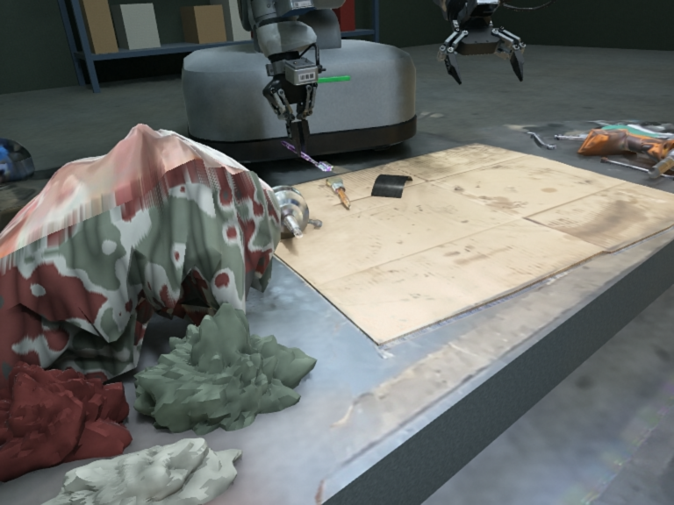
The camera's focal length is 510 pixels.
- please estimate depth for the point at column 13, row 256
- 47.5 centimeters
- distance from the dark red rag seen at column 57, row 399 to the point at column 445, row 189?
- 81.3 centimeters
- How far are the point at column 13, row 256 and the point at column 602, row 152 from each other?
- 122.6 centimeters
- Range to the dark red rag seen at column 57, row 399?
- 45.2 centimeters
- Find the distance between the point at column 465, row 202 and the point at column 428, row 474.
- 58.7 centimeters
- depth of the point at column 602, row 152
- 122.7 centimeters
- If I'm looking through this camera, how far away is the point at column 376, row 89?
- 117.7 centimeters
